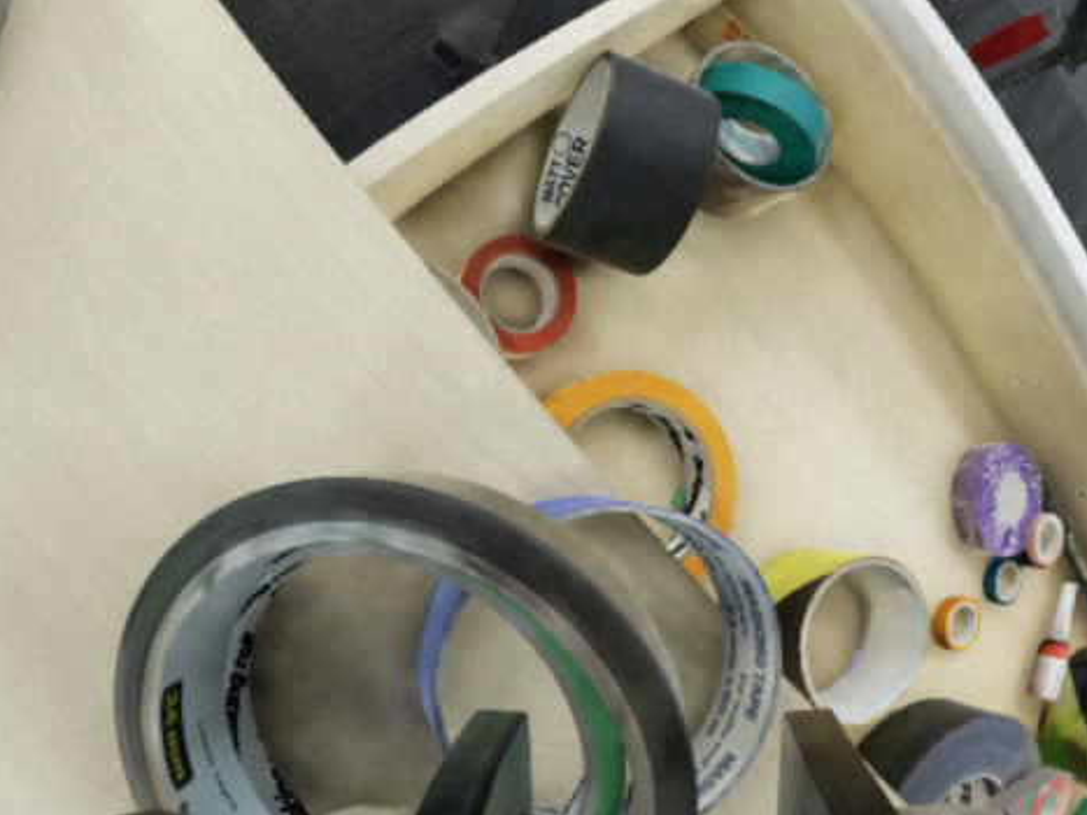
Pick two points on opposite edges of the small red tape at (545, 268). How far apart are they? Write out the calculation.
Real size ≈ 5.1 cm
Opposite edges: (493, 240), (553, 341)
Apparent size = √((553 − 493)² + (341 − 240)²) = 117 px
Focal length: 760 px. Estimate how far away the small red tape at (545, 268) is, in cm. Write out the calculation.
Distance = focal length × real size ÷ apparent size = 760 × 5.1 ÷ 117 = 33.1 cm
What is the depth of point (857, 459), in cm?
41.2
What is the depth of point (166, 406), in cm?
14.5
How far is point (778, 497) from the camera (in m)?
0.387
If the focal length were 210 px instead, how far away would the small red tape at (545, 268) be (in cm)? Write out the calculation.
Distance = focal length × real size ÷ apparent size = 210 × 5.1 ÷ 117 = 9.2 cm
